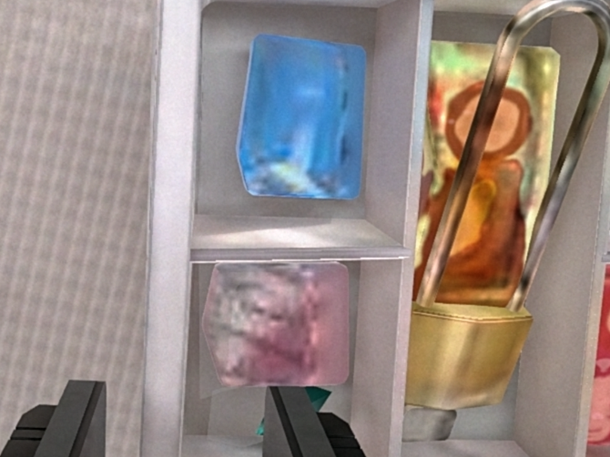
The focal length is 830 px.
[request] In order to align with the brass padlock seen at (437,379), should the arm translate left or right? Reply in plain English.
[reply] To grasp the brass padlock seen at (437,379), the jaws have to slide right.
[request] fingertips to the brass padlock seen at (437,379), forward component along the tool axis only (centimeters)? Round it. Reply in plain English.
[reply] Along the gripper's pointing direction, the brass padlock seen at (437,379) lies ahead of the fingertips by 5 cm.
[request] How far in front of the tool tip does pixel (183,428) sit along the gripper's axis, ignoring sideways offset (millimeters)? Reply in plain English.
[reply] Only counting the approach direction, pixel (183,428) is forward of the fingertip plane by 65 mm.
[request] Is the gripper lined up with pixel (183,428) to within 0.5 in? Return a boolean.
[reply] False
